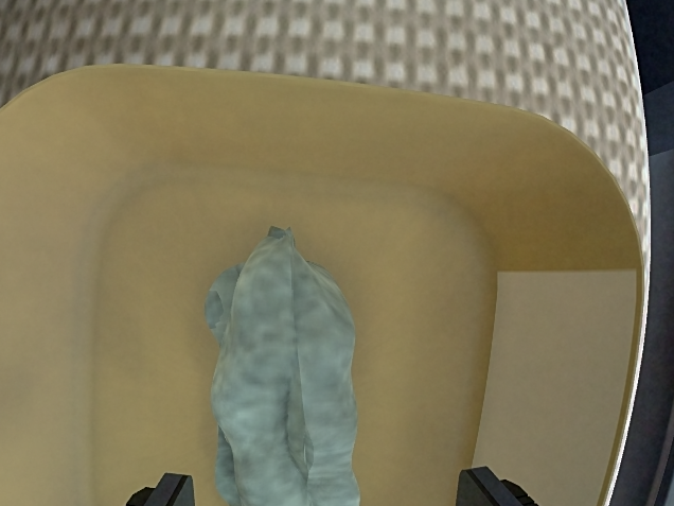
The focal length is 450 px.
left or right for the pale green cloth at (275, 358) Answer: For the pale green cloth at (275, 358), it's left.
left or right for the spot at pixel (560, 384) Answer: For the spot at pixel (560, 384), it's right.
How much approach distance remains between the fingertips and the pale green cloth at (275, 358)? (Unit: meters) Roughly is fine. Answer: Estimated 0.02 meters.
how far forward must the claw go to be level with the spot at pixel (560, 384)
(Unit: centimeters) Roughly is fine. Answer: Estimated 1 centimeter.
